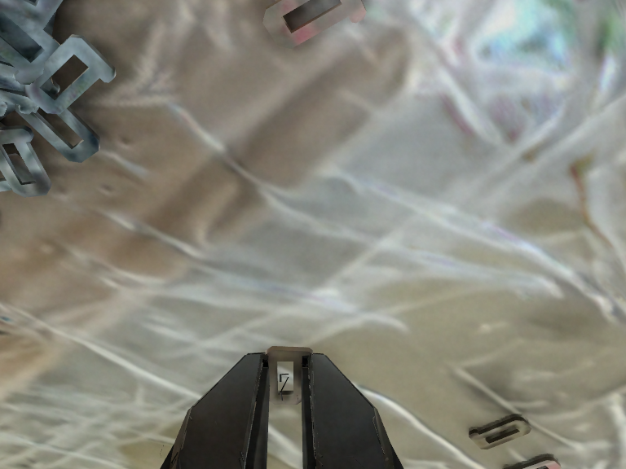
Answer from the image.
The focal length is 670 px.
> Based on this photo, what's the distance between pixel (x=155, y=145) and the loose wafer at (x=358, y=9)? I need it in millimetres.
34 mm
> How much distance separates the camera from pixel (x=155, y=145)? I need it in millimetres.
94 mm
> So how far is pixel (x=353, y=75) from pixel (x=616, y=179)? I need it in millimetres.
42 mm
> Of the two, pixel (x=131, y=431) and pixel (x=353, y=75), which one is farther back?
pixel (x=131, y=431)
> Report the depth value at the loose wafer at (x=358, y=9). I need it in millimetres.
80 mm
